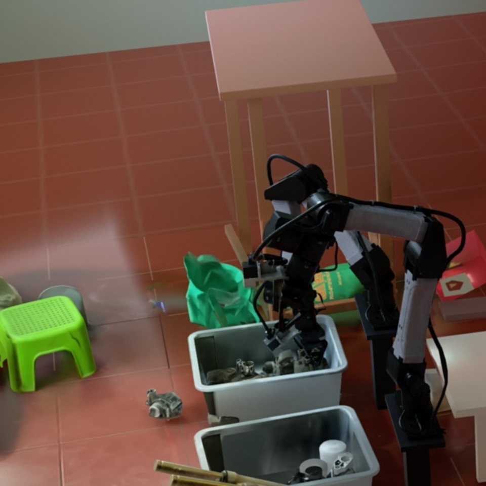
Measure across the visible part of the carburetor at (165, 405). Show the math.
Physical size ≈ 9.8 cm
Endpoints: (145, 401), (182, 409)
Size in pixels = √((182 - 145)² + (409 - 401)²) = 38 px
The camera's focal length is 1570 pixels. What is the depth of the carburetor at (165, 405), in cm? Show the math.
Distance = focal length · physical size / size in pixels = 1570 · 9.8 / 38 = 404.9 cm
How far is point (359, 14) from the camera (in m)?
4.424
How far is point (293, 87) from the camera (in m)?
3.922
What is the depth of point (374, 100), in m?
4.011
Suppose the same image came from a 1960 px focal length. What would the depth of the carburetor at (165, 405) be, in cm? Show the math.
Distance = focal length · physical size / size in pixels = 1960 · 9.8 / 38 = 505.5 cm
